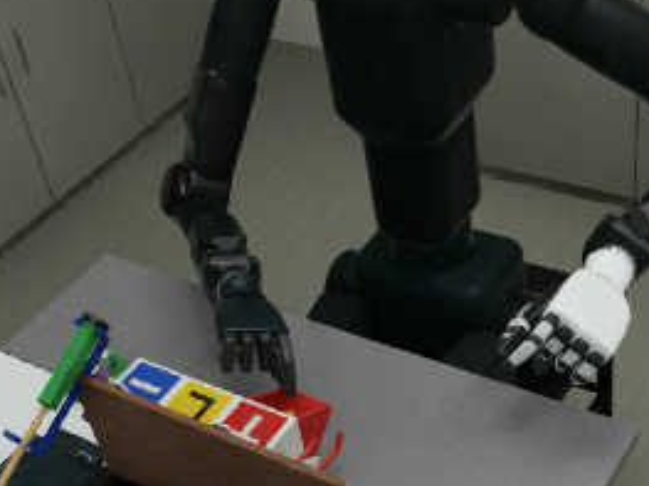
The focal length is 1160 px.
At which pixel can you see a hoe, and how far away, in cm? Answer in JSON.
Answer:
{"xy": [87, 331], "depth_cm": 128.7}

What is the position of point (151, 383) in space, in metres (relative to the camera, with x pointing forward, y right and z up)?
(1.337, -0.203, -0.165)

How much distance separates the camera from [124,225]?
125.13 inches

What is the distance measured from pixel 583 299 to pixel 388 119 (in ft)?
1.308

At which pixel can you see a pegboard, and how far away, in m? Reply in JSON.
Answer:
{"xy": [203, 484], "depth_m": 1.282}

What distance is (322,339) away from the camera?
1570 mm

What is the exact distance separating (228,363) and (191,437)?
0.130 meters

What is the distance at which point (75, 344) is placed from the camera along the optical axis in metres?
1.284

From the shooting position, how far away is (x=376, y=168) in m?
1.652

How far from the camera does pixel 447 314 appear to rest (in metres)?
1.767

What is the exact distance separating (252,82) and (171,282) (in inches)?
12.64

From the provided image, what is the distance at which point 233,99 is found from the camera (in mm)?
1628

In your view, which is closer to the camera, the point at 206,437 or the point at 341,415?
the point at 206,437

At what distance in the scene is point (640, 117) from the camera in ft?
8.915

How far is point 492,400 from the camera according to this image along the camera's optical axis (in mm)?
1434

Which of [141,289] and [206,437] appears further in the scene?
[141,289]

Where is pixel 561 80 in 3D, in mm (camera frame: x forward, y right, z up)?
(2781, 549, 376)
